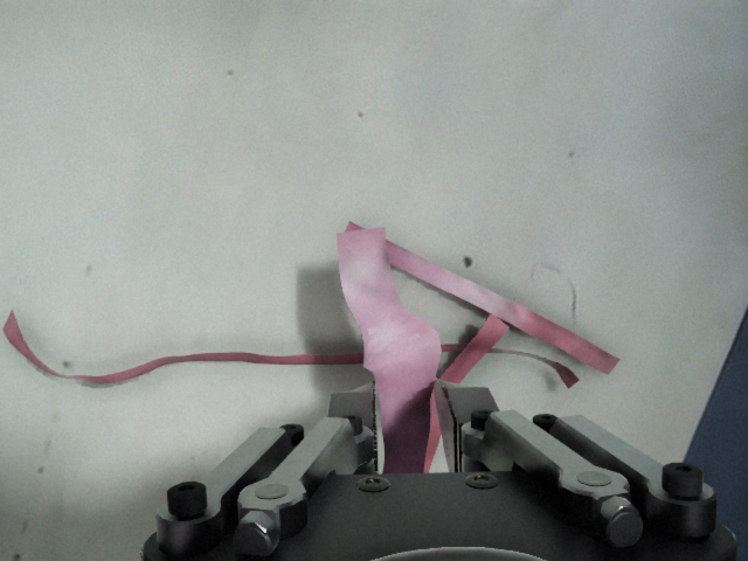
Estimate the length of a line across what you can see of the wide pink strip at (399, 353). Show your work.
True size ≈ 7.3 cm
Opposite edges: (372, 229), (424, 464)
Size in pixels = √((424 - 372)² + (464 - 229)²) = 241 px
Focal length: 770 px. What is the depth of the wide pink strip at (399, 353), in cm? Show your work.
Depth = focal length × true size / size in pixels = 770 × 7.3 / 241 = 23.3 cm
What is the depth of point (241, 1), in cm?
25.6
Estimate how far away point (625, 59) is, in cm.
25.9
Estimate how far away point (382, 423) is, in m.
0.228
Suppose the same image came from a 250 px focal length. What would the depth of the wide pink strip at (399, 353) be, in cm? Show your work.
Depth = focal length × true size / size in pixels = 250 × 7.3 / 241 = 7.6 cm
